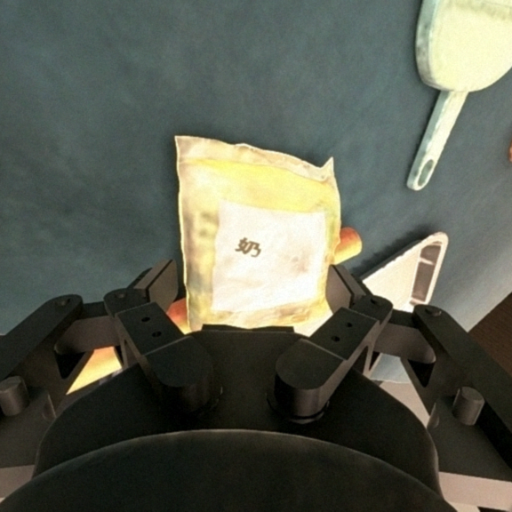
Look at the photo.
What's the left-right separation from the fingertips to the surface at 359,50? Just about 6.4 cm to the right.
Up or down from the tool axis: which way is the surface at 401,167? For pointing at the surface at 401,167, the required vertical shift in the tool frame is up.
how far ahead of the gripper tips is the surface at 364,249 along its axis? Approximately 12.2 cm.
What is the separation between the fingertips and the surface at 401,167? The fingertips are 17.5 cm from the surface at 401,167.
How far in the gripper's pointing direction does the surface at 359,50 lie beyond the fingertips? Something like 4.8 cm.
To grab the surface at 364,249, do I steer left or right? Going by the photo, right.
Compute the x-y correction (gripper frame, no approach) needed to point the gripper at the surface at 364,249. The in-plane displacement from the gripper axis to the surface at 364,249 amounts to 11.6 cm to the right and 2.7 cm down.
